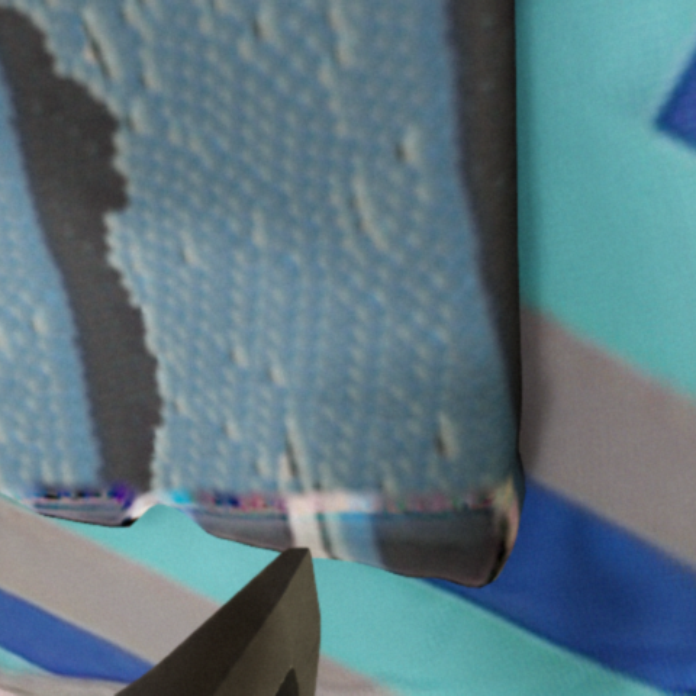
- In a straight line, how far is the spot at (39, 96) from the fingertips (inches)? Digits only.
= 5.6
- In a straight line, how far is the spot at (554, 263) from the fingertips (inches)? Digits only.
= 3.4
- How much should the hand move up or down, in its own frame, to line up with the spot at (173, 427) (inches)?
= down: 1.3
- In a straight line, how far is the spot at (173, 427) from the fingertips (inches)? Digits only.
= 4.6
